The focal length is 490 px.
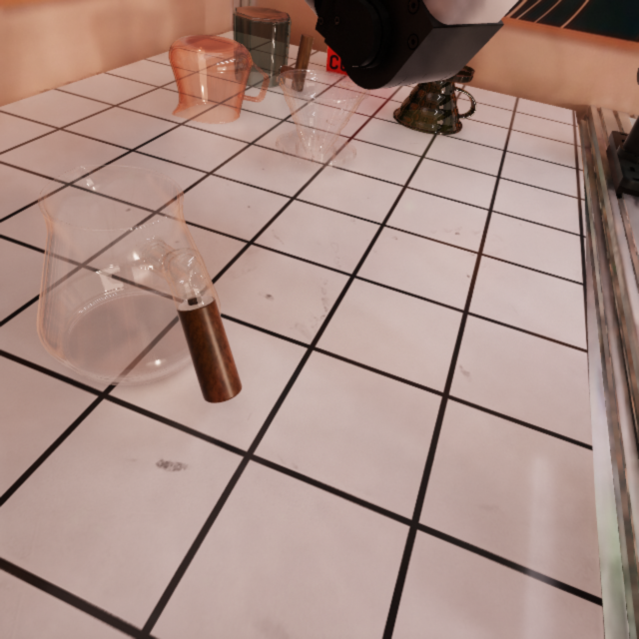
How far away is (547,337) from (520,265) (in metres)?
0.104

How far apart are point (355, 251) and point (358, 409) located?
0.187m

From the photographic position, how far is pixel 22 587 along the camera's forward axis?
223 millimetres

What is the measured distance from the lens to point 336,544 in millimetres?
254

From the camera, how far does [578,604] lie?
246 mm

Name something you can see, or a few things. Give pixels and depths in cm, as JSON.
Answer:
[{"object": "colourless clear dripper", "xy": [319, 94], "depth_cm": 60.1}, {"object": "dark green dripper", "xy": [423, 106], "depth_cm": 70.9}, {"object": "transparent container", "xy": [216, 91], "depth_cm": 61.2}, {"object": "clear glass pot", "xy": [163, 313], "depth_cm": 28.5}]

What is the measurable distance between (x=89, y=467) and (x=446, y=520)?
0.198 meters

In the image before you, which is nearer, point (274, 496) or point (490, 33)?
point (274, 496)

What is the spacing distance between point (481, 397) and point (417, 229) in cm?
22.0

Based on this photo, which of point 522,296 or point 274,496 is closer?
point 274,496

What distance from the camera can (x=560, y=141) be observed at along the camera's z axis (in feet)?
2.494

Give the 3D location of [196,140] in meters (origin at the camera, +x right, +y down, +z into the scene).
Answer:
(-0.151, -0.219, 0.603)

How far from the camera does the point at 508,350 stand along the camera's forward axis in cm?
38.2

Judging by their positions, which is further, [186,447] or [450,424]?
[450,424]

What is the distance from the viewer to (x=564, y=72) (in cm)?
93.1

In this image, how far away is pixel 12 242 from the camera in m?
0.410

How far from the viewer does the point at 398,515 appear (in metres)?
0.270

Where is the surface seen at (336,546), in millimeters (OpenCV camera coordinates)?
(9, 117, 253)
